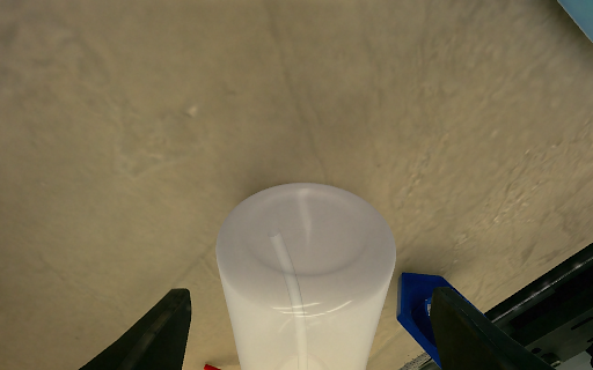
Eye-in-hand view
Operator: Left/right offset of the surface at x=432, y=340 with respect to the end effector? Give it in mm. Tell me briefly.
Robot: Just about 65 mm to the right.
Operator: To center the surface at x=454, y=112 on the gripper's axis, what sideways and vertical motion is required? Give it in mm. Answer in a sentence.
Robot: The sideways and vertical offset from the gripper's axis to the surface at x=454, y=112 is 58 mm to the right and 72 mm up.
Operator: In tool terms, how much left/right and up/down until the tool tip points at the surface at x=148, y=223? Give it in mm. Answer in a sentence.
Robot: That's 63 mm to the left and 28 mm up.
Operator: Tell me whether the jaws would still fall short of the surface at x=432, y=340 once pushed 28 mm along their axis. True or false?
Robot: True
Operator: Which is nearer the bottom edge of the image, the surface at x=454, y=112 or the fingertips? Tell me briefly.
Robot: The fingertips are nearer the bottom of the image than the surface at x=454, y=112.
